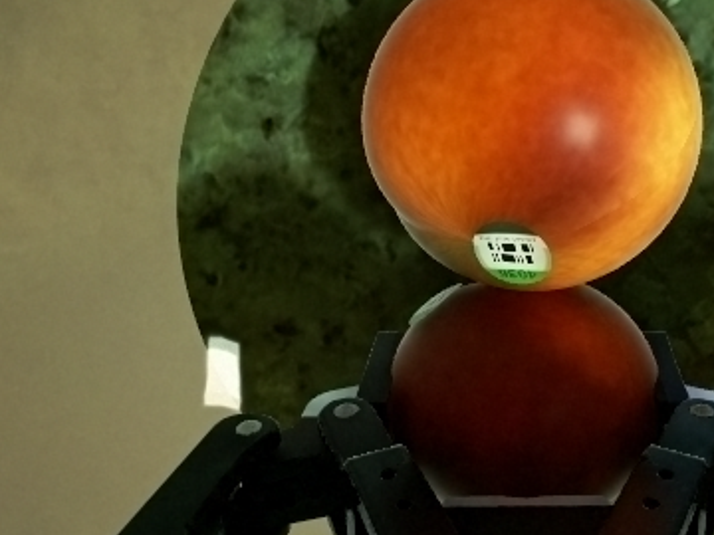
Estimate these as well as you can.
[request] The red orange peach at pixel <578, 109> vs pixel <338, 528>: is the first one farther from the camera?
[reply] No.
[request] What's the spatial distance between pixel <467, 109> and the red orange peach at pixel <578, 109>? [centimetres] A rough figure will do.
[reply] 2
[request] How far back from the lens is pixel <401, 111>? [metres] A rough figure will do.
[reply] 0.15
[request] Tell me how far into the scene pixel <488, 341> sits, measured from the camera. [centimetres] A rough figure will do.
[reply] 17
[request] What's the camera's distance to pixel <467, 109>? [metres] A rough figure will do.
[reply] 0.14
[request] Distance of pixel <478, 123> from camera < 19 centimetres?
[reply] Yes.
